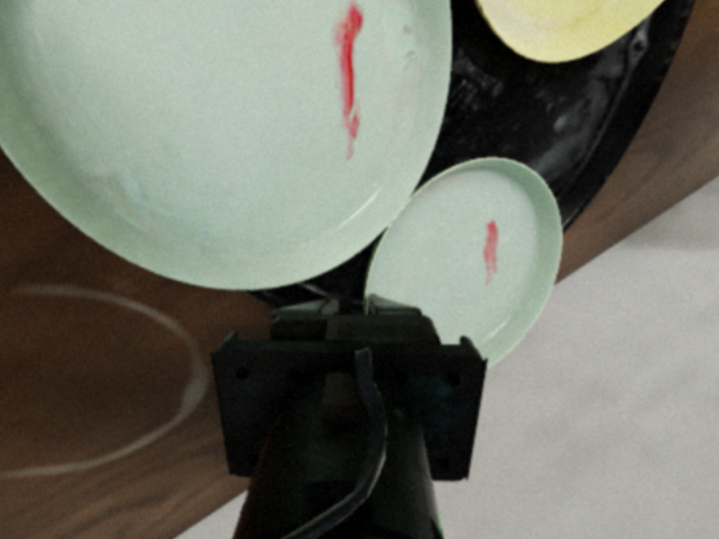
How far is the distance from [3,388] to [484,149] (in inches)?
12.95

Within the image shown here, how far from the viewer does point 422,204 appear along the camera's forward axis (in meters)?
0.226

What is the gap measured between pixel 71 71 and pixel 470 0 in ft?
0.618

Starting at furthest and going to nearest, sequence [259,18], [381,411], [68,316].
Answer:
[68,316], [259,18], [381,411]

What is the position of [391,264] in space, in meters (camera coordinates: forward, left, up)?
(0.233, -0.023, 0.004)

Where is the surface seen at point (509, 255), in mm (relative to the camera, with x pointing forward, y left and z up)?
(277, -131, 13)

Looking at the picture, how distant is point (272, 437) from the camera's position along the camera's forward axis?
0.100 meters

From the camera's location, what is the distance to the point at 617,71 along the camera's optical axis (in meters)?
0.243

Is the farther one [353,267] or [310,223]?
[353,267]

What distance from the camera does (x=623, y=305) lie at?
345mm

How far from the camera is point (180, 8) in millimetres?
110

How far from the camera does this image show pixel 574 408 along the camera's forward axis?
0.295 metres

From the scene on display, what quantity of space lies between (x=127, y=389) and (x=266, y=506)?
0.624 feet

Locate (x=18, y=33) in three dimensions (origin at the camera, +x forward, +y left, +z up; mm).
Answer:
(93, 102, 71)

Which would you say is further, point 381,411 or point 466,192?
point 466,192

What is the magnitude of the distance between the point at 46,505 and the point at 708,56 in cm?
65.7

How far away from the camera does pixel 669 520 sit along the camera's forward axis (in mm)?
231

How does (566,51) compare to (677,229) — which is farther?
(677,229)

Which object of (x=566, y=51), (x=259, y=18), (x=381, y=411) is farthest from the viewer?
(x=566, y=51)

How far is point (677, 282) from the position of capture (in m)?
0.345

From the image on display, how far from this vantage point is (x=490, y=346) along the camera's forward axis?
0.974 feet

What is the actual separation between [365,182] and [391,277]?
0.076 m

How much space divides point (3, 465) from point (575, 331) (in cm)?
47.9
